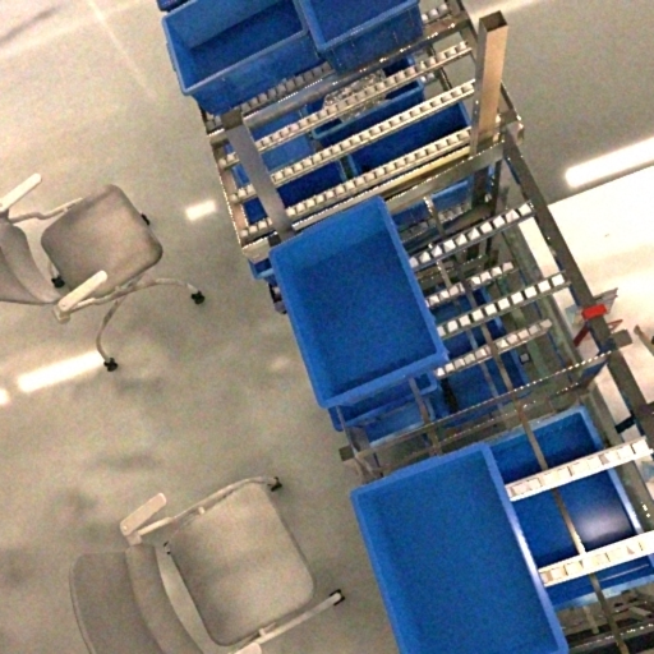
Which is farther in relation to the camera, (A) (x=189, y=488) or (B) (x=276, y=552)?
(A) (x=189, y=488)

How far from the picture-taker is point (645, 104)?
314.4 cm

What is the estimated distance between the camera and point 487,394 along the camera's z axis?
2.618 meters

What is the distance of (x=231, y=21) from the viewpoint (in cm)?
260.7

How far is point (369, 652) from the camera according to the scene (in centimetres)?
265.6

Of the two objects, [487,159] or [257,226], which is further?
[257,226]

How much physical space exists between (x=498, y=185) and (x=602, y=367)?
2.186 feet

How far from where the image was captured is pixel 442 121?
2.779 m

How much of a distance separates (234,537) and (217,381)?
0.835m

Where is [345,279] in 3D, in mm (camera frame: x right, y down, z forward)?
(54, -139, 2041)

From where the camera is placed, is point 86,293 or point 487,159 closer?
point 487,159

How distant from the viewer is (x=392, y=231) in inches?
72.16

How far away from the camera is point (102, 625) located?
204.1cm

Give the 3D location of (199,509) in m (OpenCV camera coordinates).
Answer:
(-0.446, 0.638, 2.468)

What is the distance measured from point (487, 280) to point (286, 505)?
4.093ft

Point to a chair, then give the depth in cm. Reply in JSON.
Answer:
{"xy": [136, 254], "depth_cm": 280.6}

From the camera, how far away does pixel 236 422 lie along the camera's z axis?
300.7cm

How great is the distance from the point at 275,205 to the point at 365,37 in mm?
693
